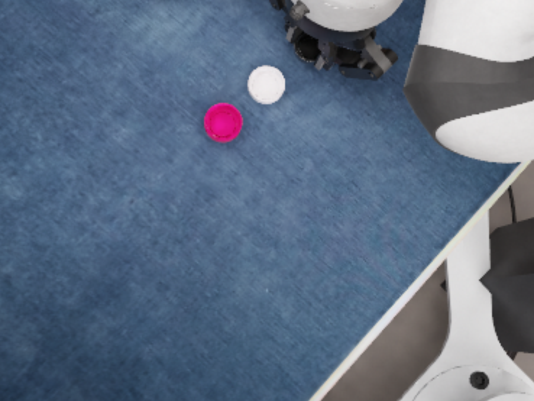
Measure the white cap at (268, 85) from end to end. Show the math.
Actual span ~ 3.3 cm
Endpoints: (247, 85), (284, 85)
Span in the image = 284 - 247 = 37 px
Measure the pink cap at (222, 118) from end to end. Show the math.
Actual span ~ 3.4 cm
Endpoints: (222, 103), (222, 141)
Span in the image = 141 - 103 = 38 px
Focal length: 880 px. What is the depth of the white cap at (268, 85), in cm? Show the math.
Depth = focal length * actual span / span in the image = 880 * 3.3 / 37 = 78.5 cm
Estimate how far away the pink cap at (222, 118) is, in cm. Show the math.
Depth = focal length * actual span / span in the image = 880 * 3.4 / 38 = 78.7 cm
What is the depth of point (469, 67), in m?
0.448
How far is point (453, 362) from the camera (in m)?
1.235
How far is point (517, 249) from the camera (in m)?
1.235
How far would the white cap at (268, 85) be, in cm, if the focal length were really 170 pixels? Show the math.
Depth = focal length * actual span / span in the image = 170 * 3.3 / 37 = 15.2 cm
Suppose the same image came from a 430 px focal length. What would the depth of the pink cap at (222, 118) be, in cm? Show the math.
Depth = focal length * actual span / span in the image = 430 * 3.4 / 38 = 38.5 cm
